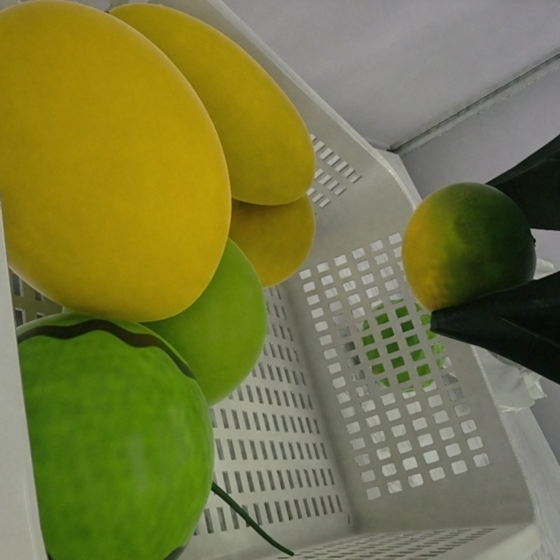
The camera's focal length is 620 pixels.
The spot at (459,30) is farther from the camera than the spot at (319,536) by 37.4 cm.
The segment joining the white plastic basket at (390,526) and the spot at (362,210) has a length of 20.7 cm.
The range from the camera to the white plastic basket at (390,526) is 36.5 cm.
